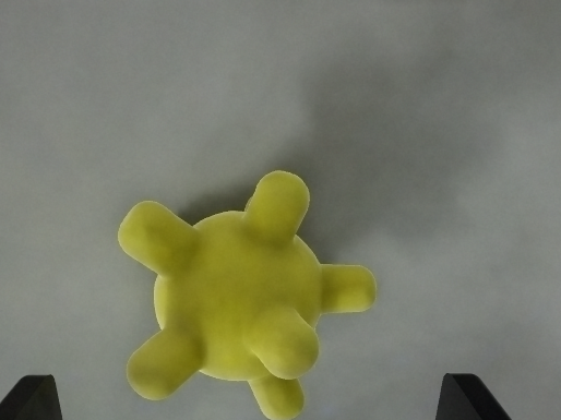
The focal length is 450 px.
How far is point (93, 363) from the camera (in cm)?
17.1
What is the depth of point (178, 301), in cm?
11.4
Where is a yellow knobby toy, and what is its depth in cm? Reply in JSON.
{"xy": [249, 265], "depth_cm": 11.1}
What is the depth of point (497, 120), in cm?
15.9
